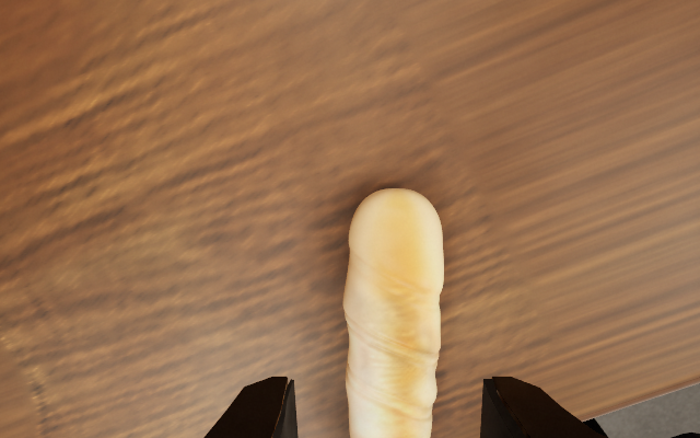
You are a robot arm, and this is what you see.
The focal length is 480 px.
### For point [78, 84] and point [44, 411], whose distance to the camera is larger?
point [44, 411]

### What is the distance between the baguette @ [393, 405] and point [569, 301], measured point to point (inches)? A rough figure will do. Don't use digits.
three inches

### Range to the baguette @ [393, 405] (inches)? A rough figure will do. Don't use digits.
six inches

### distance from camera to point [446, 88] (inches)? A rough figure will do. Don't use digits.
six inches

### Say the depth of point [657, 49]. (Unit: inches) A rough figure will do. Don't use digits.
six inches

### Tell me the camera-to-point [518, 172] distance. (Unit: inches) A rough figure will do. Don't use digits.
six inches

